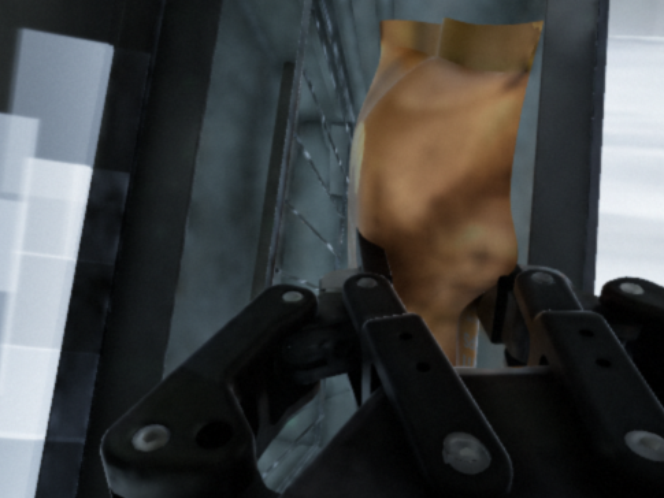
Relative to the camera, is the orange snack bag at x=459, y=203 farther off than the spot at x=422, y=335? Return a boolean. True
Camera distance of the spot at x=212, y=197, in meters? ~0.259 m
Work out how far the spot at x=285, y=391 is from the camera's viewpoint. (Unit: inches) ~4.9 in
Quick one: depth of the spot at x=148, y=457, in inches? ~3.1 in
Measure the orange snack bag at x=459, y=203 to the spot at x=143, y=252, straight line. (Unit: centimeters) ~13.2 cm
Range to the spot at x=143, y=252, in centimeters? ~20.4 cm
